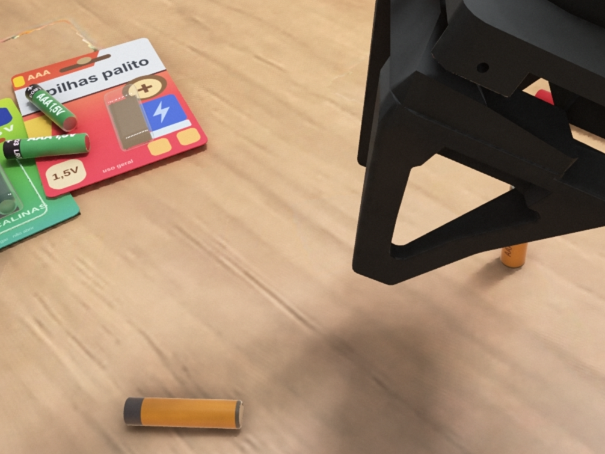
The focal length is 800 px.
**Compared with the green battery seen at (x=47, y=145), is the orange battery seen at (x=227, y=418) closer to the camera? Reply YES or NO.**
YES.

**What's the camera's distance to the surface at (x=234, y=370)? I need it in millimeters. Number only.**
317

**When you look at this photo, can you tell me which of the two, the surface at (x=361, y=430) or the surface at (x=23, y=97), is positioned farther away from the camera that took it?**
surface at (x=23, y=97)

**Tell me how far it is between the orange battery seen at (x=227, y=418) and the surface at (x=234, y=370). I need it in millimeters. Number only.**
29

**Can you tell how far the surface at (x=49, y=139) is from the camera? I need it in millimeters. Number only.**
409

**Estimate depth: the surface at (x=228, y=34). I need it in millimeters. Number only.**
495

